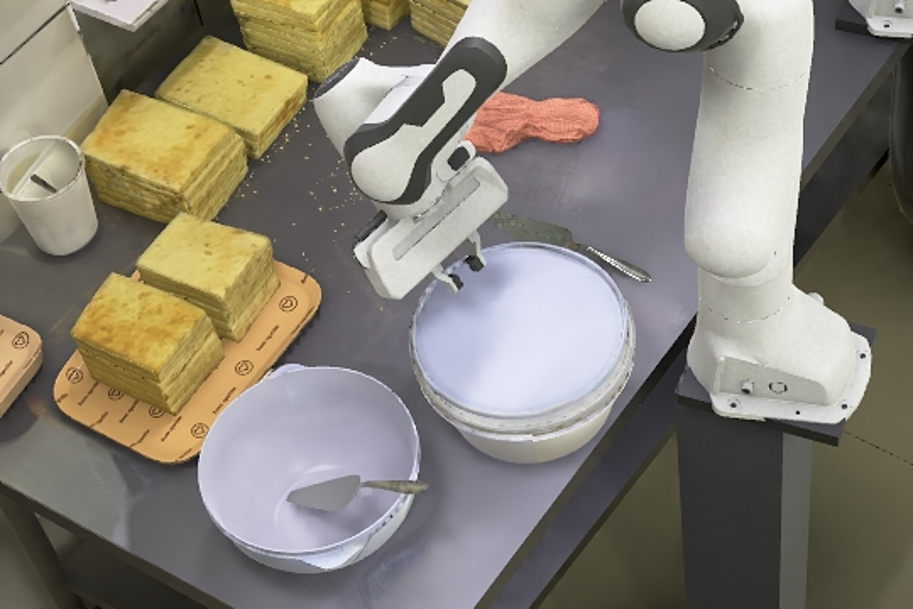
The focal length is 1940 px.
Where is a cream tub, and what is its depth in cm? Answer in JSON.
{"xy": [540, 452], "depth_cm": 230.8}
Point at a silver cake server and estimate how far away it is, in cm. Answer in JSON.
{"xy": [519, 224], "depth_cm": 258.3}
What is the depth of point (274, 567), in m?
2.205
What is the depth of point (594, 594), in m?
3.175
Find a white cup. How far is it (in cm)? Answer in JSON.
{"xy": [58, 158], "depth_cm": 260.4}
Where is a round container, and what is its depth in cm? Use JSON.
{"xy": [523, 367], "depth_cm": 228.4}
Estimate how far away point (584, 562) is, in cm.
321.4
